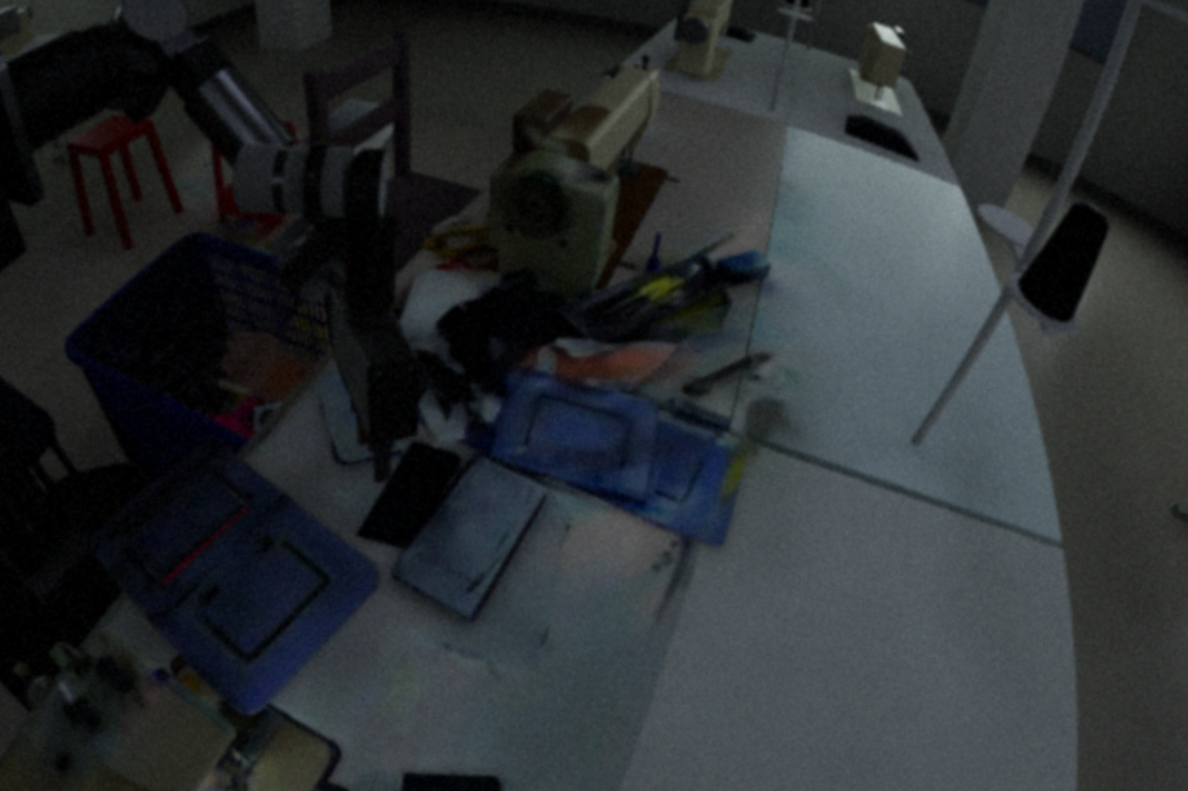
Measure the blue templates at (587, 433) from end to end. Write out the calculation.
True size: about 18.3 cm
Edge pixels: (501, 409), (651, 452)
Size in the image = sqrt((651 - 501)^2 + (452 - 409)^2) = 156 px
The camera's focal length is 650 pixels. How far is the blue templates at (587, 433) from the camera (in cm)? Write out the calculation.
Distance = focal length * true size / size in the image = 650 * 18.3 / 156 = 76.2 cm
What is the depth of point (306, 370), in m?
1.281
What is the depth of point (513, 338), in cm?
81.3
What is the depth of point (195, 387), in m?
1.168
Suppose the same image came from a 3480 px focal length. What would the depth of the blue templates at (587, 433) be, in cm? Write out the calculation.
Distance = focal length * true size / size in the image = 3480 * 18.3 / 156 = 408.2 cm
